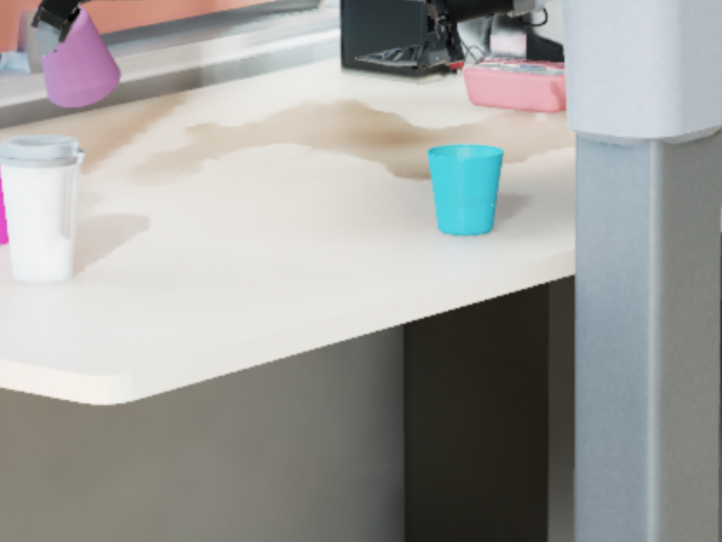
the blue plastic cup at column 470, row 196 z-depth - 13.5 feet
Distance (the blue plastic cup at column 470, row 196, the surface at column 648, row 149) - 0.9 feet
estimated depth of the coffee cup at column 51, row 215 - 12.8 feet
d(the surface at column 38, row 253, the surface at column 596, row 350) - 1.8 feet
measured depth of the surface at column 449, row 9 - 13.5 feet
depth of the surface at column 648, row 149 - 12.8 feet
the surface at column 596, row 350 depth (from camera) - 13.1 feet
sensor-to-surface at column 38, row 253 distance - 12.8 feet
